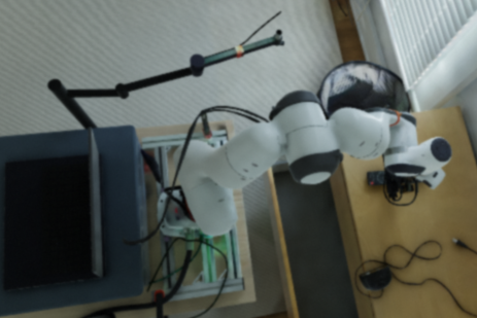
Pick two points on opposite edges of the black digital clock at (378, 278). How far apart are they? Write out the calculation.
Physical span ≈ 9.7 cm
Edges: (362, 284), (391, 274)
Span in the image = √((391 - 362)² + (284 - 274)²) = 31 px
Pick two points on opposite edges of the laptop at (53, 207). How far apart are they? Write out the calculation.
Physical span ≈ 25.9 cm
Edges: (4, 210), (103, 206)
Span in the image = √((103 - 4)² + (210 - 206)²) = 99 px
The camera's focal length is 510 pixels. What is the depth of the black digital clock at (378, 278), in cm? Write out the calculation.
Depth = focal length × physical span / span in the image = 510 × 9.7 / 31 = 159.6 cm
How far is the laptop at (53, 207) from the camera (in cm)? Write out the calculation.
Depth = focal length × physical span / span in the image = 510 × 25.9 / 99 = 133.4 cm
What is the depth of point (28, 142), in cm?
146.4
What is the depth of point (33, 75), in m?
2.423
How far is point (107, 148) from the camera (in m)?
1.495
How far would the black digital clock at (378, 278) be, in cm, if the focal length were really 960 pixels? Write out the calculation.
Depth = focal length × physical span / span in the image = 960 × 9.7 / 31 = 300.4 cm
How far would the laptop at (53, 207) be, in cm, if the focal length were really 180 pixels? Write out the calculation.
Depth = focal length × physical span / span in the image = 180 × 25.9 / 99 = 47.1 cm
